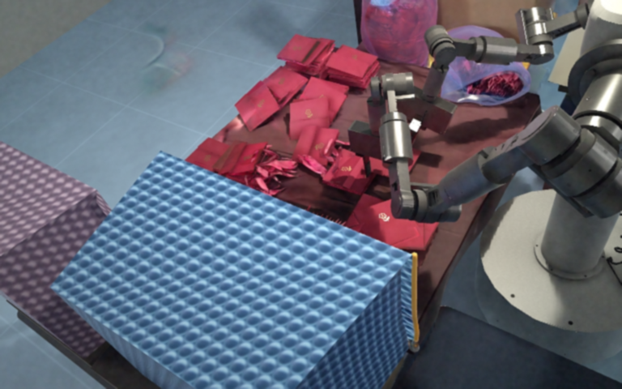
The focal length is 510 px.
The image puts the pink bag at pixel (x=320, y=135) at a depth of 1.67 meters.
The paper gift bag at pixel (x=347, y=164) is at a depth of 1.58 meters.
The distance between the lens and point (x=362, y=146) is 1.40 meters.
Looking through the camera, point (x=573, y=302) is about 1.44 meters away.
